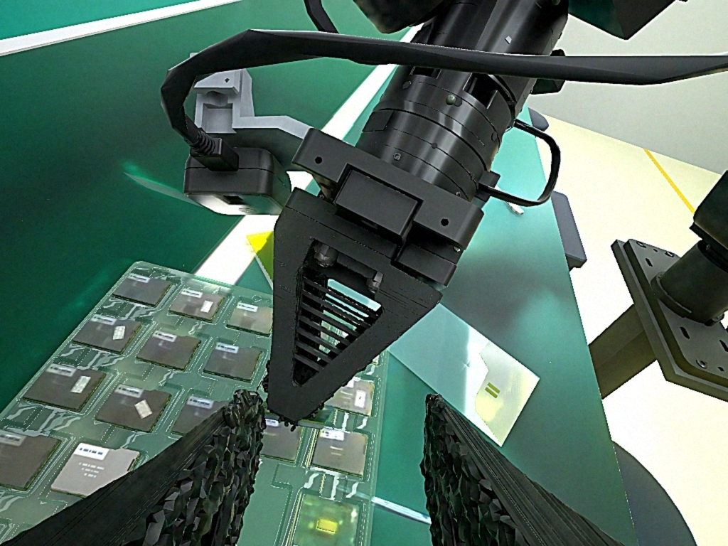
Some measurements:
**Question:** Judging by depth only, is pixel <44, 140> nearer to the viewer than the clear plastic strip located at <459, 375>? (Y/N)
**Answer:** N

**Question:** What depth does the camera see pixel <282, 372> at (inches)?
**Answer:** 6.0

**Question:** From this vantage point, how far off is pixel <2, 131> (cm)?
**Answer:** 38.3

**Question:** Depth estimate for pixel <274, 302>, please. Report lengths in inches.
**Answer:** 5.9

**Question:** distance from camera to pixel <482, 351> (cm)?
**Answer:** 32.0

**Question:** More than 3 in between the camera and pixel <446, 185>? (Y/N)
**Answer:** Y

